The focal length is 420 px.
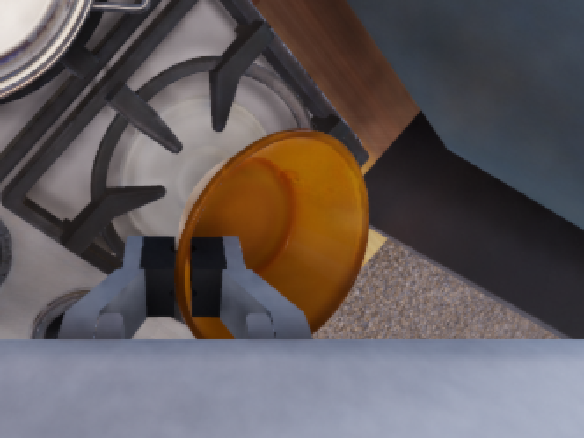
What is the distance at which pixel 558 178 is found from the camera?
17.2cm

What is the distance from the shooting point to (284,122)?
222mm

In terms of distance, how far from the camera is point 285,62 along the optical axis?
19.6cm

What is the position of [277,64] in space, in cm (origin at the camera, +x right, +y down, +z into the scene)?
(-1.1, -7.5, 19.9)

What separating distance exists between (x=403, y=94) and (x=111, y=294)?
8.94 inches

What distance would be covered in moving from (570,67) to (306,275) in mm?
102

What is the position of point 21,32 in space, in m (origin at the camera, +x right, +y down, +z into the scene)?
(-0.094, -0.065, 0.120)

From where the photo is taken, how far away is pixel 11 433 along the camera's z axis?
6.1 cm

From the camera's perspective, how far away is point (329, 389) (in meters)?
0.081

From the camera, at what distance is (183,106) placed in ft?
0.603

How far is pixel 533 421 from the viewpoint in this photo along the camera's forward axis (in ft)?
0.281

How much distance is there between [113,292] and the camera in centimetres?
9.9

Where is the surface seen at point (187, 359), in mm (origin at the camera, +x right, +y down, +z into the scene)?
(-21, 25, 79)

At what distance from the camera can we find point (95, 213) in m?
0.165
